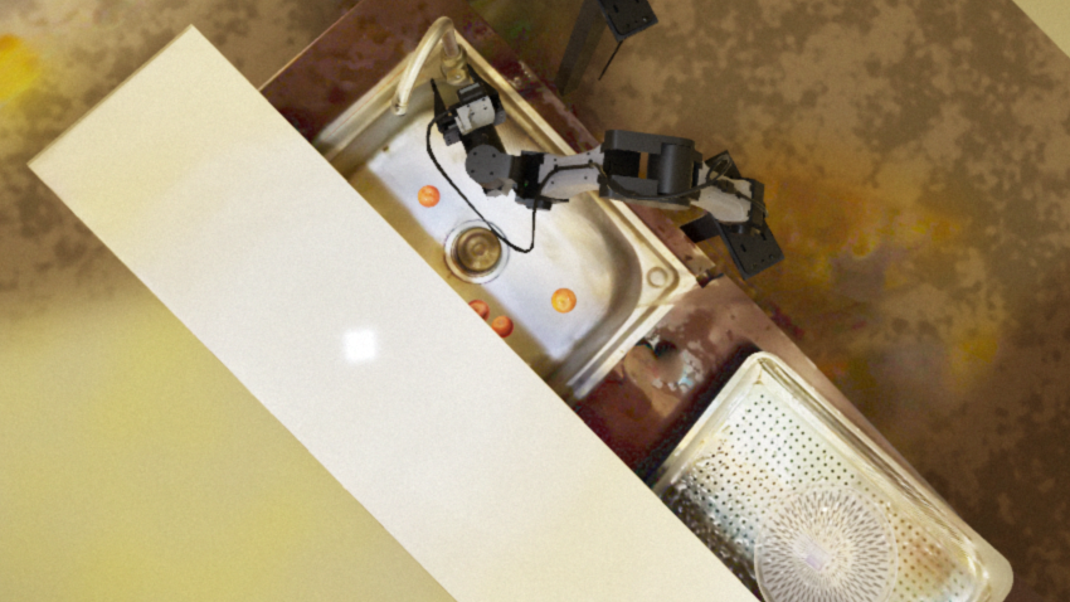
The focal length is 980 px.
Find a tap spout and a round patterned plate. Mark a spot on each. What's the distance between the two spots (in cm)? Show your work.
Tap spout: pixel (455, 49), depth ≈ 152.8 cm
Round patterned plate: pixel (812, 583), depth ≈ 159.9 cm
Gap across the image ≈ 103.1 cm
Depth gap = 159.9 - 152.8 = 7.1 cm
Distance = √(gap across the image² + depth gap²) = √(103.1² + 7.1²) = 103.3 cm
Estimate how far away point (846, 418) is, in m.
1.604
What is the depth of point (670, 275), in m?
1.646
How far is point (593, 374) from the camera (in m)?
1.605
